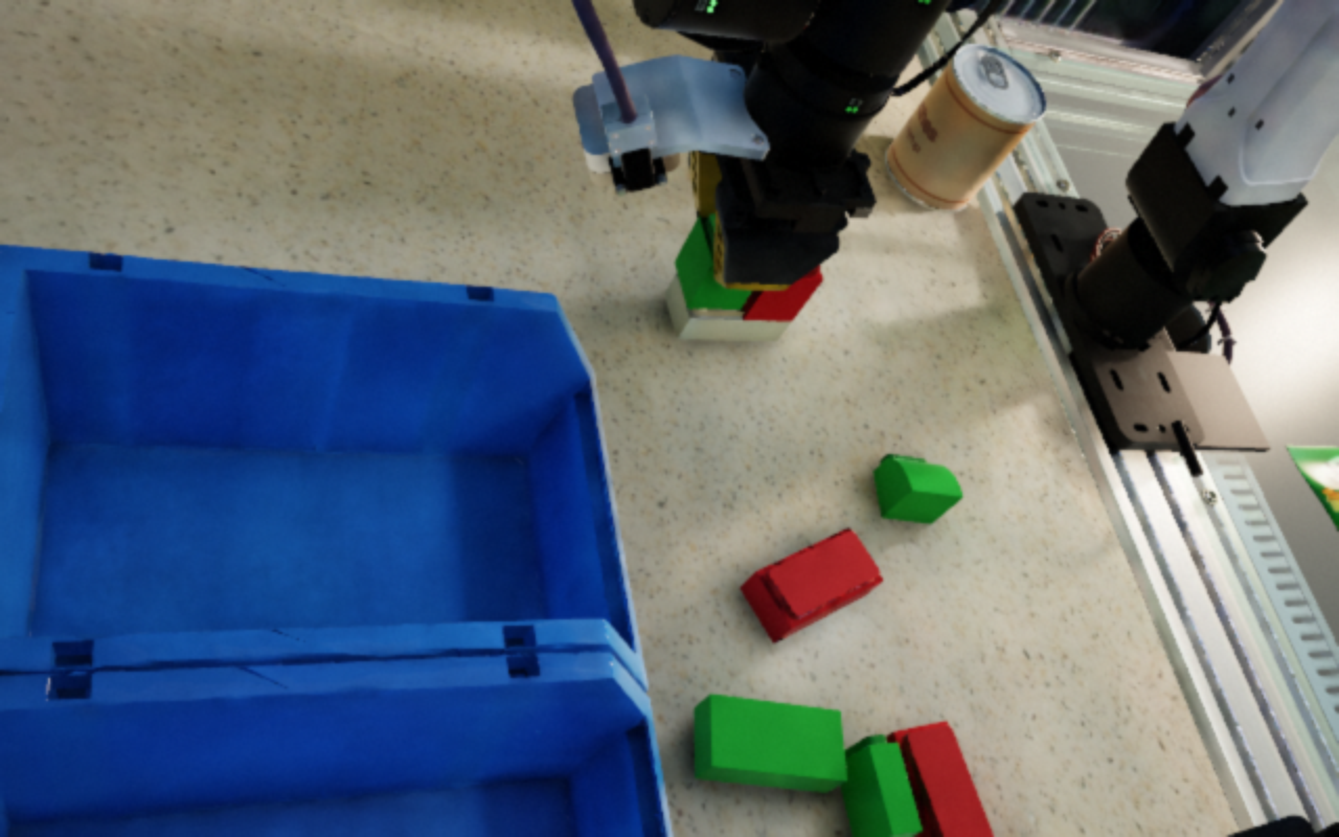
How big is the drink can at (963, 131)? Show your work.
Physical size: about 11.0 cm
Endpoints: (912, 200), (1017, 60)
Apparent size = sqrt((1017 - 912)^2 + (200 - 60)^2) = 175 px
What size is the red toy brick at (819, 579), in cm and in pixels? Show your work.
Physical size: about 6.6 cm
Endpoints: (754, 613), (869, 555)
Apparent size = sqrt((869 - 754)^2 + (613 - 555)^2) = 129 px
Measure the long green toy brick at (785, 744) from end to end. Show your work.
Physical size: about 6.7 cm
Endpoints: (694, 735), (845, 751)
Apparent size = sqrt((845 - 694)^2 + (751 - 735)^2) = 152 px
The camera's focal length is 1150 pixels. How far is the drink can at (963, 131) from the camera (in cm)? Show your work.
Distance from the camera = focal length * physical size / apparent size = 1150 * 11.0 / 175 = 72.3 cm
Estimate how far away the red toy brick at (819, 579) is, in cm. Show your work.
Distance from the camera = focal length * physical size / apparent size = 1150 * 6.6 / 129 = 58.8 cm
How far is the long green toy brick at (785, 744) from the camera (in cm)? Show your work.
Distance from the camera = focal length * physical size / apparent size = 1150 * 6.7 / 152 = 50.7 cm
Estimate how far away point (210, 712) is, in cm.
34.4
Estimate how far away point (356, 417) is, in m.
0.498
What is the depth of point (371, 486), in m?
0.514
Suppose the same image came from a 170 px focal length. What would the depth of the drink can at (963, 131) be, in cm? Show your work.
Distance from the camera = focal length * physical size / apparent size = 170 * 11.0 / 175 = 10.7 cm
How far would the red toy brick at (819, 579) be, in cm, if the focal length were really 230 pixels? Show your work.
Distance from the camera = focal length * physical size / apparent size = 230 * 6.6 / 129 = 11.8 cm
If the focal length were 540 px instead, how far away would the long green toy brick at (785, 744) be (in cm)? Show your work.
Distance from the camera = focal length * physical size / apparent size = 540 * 6.7 / 152 = 23.8 cm
